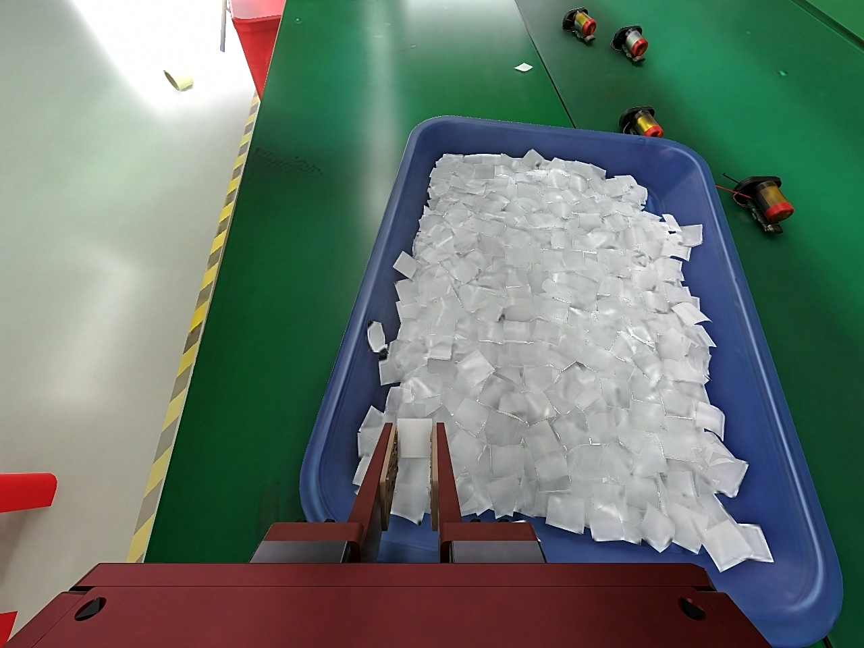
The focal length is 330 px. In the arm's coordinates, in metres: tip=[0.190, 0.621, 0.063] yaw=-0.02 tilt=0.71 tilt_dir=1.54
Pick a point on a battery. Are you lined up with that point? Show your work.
Battery: at (774, 207)
Where the gripper would land if lowered straight down: (416, 453)
Gap right in the picture ≈ 0.291 m
Gap up in the picture ≈ 0.191 m
Picture right, in the arm's axes = (cos(yaw), sin(yaw)) = (cos(-0.02), sin(-0.02)) = (1.000, -0.020)
Picture up, in the arm's axes = (-sin(yaw), cos(yaw)) = (0.020, 1.000)
Move = gap right · picture right + gap up · picture up = 0.291 · (1.000, -0.020) + 0.191 · (0.020, 1.000) = (0.295, 0.185) m
Goal = tip + move = (0.190, 0.621) + (0.295, 0.185) = (0.485, 0.806) m
Length of the move = √(0.295² + 0.185²) = 0.348 m
Lined up (within 0.02 m)? 0.348 ≥ 0.02, so no
